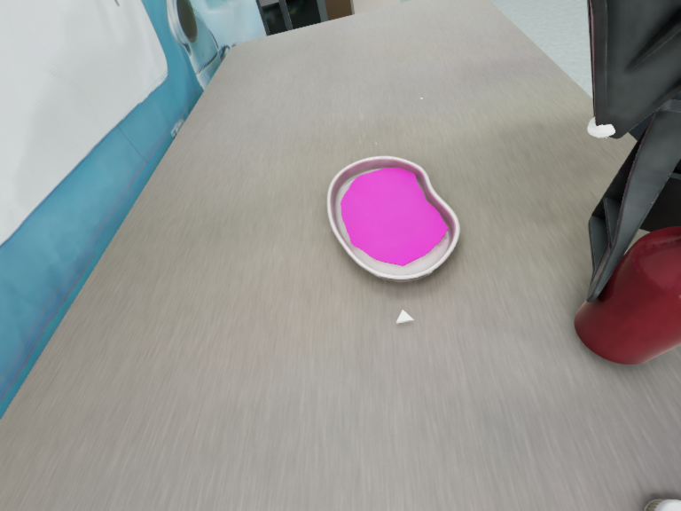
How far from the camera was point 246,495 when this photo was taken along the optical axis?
0.736 ft

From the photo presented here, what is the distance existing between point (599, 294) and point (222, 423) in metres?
0.30

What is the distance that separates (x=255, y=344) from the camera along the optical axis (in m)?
0.30

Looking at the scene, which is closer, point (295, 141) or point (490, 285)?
point (490, 285)

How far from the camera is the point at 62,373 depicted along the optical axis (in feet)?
1.06

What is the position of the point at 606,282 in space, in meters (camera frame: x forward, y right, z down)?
(0.201, 0.175, 0.018)

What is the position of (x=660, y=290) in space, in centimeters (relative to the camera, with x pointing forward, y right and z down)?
(16.5, 17.3, 1.9)

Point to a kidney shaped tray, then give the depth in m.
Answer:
(420, 269), 0.310 m

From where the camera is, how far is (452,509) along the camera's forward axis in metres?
0.20

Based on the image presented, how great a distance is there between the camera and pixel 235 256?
376 mm

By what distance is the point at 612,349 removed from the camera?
216 mm

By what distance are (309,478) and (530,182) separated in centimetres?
37.0

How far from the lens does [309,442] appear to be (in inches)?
9.34

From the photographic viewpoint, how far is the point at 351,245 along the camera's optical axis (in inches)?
13.68

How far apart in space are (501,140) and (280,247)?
0.32m

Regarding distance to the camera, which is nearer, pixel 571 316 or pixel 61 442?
pixel 571 316

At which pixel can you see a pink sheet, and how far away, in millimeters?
[412,225], 344 millimeters

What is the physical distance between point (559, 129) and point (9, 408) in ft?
2.32

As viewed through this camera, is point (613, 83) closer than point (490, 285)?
Yes
